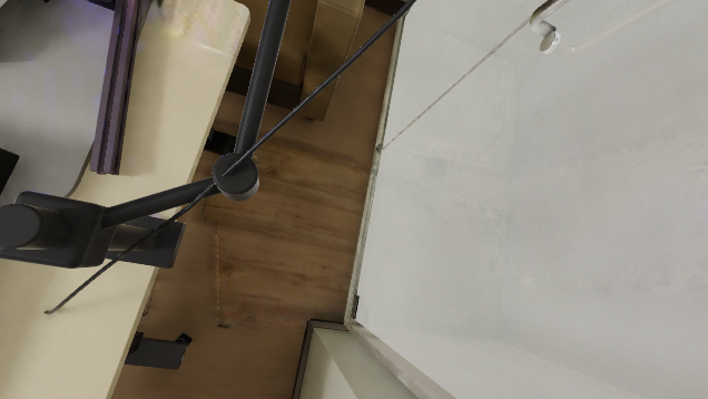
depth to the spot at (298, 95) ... 110.2 centimetres
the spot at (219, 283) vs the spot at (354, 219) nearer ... The spot at (219, 283)
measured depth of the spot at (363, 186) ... 138.5 centimetres
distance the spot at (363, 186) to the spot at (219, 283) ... 70.3 centimetres
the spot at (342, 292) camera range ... 128.1 centimetres
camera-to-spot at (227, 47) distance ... 55.9 centimetres
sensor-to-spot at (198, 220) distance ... 118.2 centimetres
